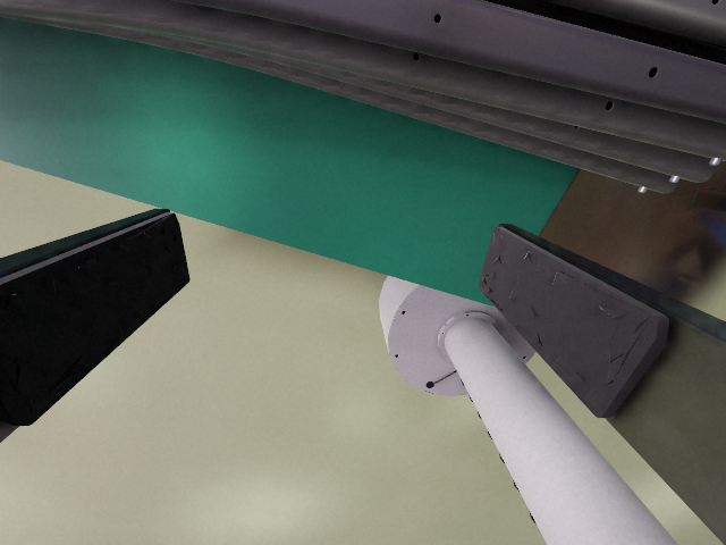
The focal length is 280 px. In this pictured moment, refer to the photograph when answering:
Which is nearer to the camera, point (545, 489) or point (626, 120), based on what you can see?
point (626, 120)

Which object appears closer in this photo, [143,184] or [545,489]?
[143,184]

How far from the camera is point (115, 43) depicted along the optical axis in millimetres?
199

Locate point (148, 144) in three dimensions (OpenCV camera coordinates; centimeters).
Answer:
(-17.4, -10.3, 22.6)

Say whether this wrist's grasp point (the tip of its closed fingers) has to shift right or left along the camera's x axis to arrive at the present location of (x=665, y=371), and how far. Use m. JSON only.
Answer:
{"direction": "right", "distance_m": 0.053}

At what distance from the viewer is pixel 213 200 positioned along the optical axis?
247 mm

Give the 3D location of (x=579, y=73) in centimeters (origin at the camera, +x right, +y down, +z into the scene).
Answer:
(13.3, -12.2, 17.2)

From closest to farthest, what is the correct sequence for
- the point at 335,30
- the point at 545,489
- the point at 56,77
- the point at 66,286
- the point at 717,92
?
the point at 66,286 < the point at 335,30 < the point at 717,92 < the point at 56,77 < the point at 545,489

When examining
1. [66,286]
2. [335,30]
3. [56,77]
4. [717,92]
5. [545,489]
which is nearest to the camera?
[66,286]

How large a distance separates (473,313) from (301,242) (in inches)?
27.55

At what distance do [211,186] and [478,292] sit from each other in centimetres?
28.2

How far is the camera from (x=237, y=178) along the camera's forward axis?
0.793 feet

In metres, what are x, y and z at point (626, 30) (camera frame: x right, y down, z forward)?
(0.169, -0.155, 0.179)

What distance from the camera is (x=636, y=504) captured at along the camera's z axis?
403 millimetres

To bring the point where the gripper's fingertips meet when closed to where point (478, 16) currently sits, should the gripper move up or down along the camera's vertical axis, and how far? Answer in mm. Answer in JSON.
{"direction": "up", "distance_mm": 138}

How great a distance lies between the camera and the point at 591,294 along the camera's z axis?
52 millimetres

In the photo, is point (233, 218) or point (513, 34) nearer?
point (513, 34)

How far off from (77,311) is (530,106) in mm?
251

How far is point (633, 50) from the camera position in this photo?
0.555 ft

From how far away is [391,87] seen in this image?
0.196 metres

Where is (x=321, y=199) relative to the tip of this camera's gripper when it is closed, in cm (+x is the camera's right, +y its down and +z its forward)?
(-3.1, -6.0, 16.5)

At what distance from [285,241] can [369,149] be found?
113 mm

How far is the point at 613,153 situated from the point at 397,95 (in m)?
0.182

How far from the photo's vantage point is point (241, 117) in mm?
223

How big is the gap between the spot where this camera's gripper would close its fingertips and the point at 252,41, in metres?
0.166

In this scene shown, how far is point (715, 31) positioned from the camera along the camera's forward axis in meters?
0.169

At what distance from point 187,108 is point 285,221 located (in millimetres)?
112
